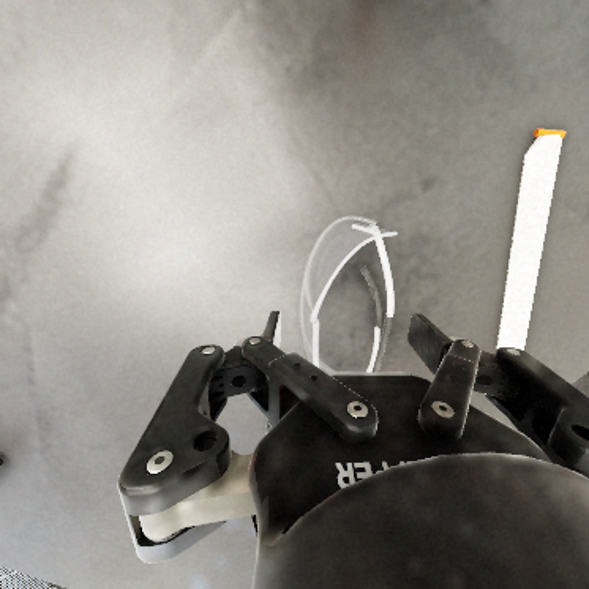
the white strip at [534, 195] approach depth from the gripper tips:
26mm
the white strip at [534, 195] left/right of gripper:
right
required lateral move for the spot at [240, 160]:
left
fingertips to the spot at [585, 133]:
216mm
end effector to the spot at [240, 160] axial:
36mm
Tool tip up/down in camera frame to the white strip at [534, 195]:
up
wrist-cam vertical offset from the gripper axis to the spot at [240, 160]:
105mm up
